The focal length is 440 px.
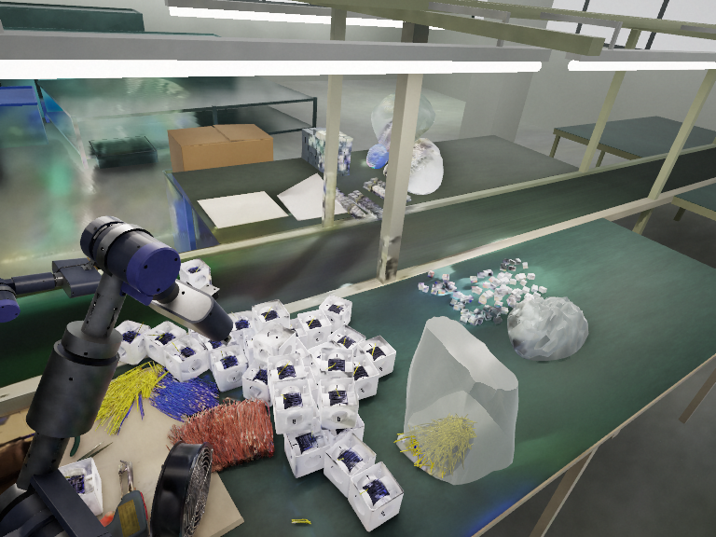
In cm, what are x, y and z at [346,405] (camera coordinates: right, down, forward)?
(-2.5, 28.9, 93.7)

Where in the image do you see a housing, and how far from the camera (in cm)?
(293, 407), 91.0 cm

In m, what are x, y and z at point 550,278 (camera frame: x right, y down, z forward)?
(0.738, 0.038, 1.698)

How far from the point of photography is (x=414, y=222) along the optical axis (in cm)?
204.9

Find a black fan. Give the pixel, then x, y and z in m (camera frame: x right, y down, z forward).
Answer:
[185,495], at (-0.286, 0.377, 0.735)

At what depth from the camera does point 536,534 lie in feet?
4.790

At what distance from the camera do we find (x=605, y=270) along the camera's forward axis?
70.25 inches

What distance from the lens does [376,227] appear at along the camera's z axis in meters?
1.974

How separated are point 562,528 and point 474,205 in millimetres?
1441

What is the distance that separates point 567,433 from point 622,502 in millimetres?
974

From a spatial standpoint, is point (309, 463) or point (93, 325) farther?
point (309, 463)

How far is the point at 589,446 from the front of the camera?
1.062 m

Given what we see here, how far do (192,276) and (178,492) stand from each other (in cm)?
80.1

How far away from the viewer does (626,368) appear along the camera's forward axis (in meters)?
1.304

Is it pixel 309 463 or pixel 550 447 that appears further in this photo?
pixel 550 447

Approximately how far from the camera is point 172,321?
4.373ft

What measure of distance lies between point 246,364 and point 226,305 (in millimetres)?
380

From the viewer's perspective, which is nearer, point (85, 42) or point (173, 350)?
point (85, 42)

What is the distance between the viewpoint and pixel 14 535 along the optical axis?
1.588 feet
